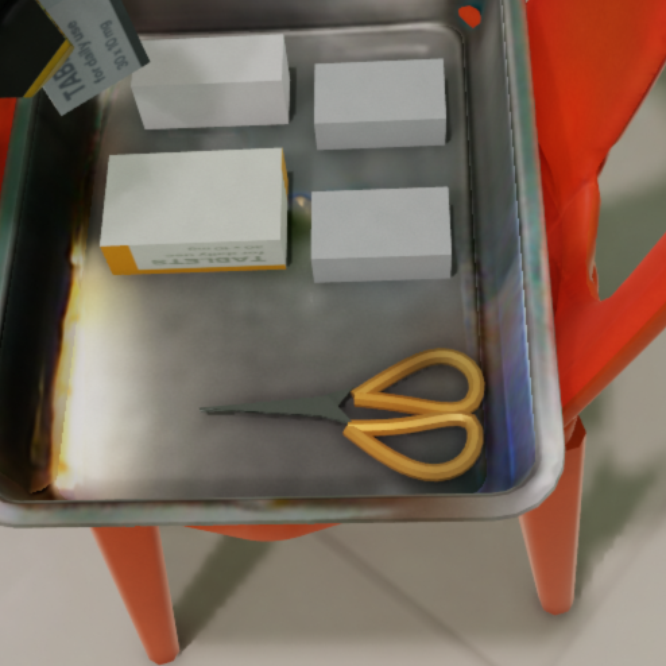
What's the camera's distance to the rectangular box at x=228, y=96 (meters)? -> Looks like 0.724 m.
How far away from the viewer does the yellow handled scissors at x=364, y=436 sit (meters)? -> It's 0.635 m away.
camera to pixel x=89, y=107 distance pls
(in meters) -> Looks like 0.761 m.
